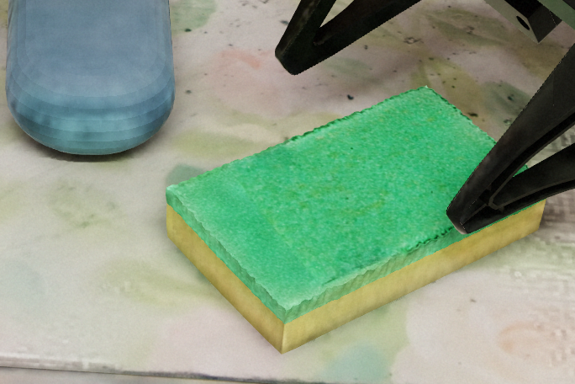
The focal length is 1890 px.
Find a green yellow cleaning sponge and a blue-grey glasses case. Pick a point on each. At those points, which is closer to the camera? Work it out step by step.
Green yellow cleaning sponge: at (292, 258), depth ≈ 61.6 cm
Blue-grey glasses case: at (97, 31), depth ≈ 68.1 cm
Depths: 61.6 < 68.1
Closer to the camera: green yellow cleaning sponge
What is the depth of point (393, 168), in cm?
65.7
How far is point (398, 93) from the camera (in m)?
0.729
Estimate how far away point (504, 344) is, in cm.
62.3
